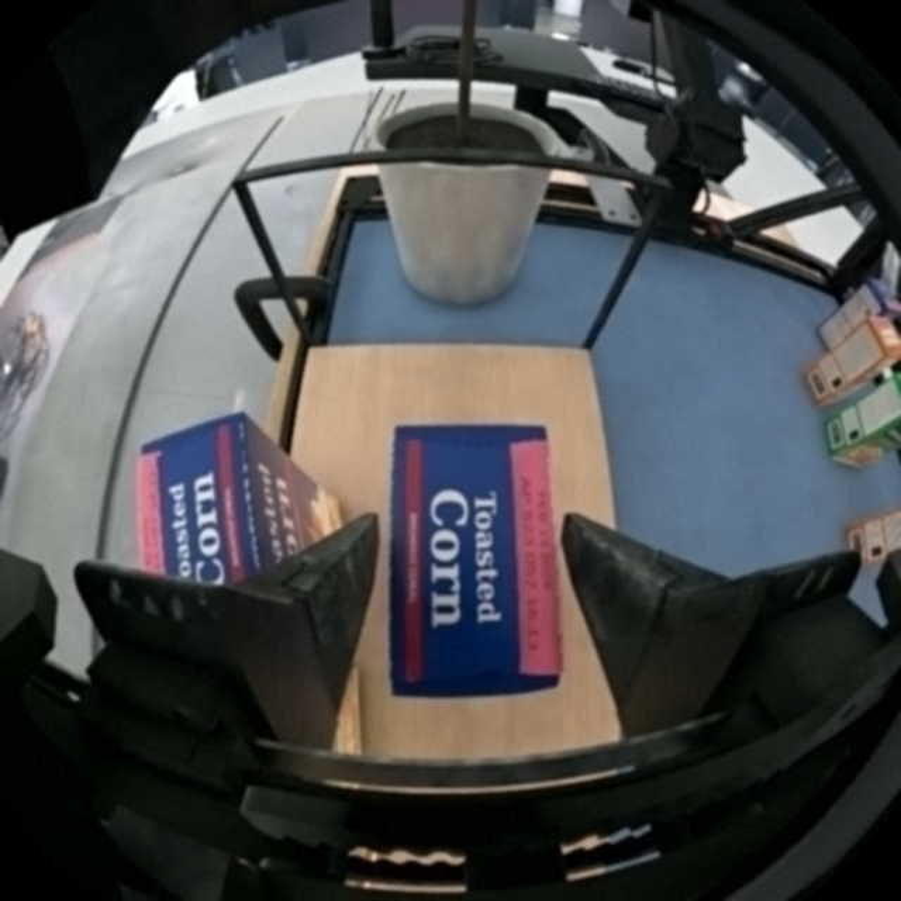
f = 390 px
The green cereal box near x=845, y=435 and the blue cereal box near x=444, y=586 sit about 0.450 m from each other.
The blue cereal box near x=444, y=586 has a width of 0.044 m.
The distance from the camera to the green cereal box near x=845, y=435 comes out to 0.263 m.
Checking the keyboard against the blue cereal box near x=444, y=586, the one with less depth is the blue cereal box.
